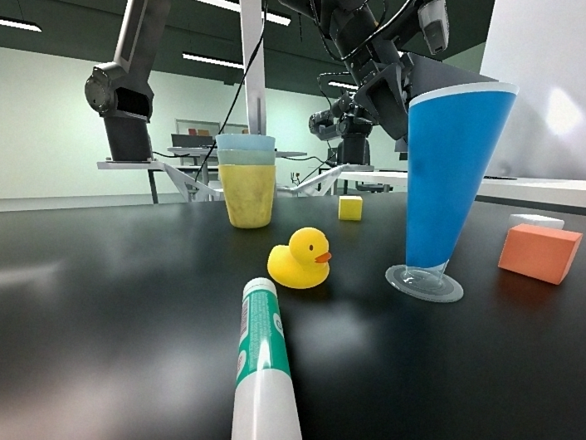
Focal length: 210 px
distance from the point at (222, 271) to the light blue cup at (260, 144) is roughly 15.7 cm
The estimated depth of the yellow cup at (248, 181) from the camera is 26.1 cm.
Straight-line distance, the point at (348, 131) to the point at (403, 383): 67.3 cm.
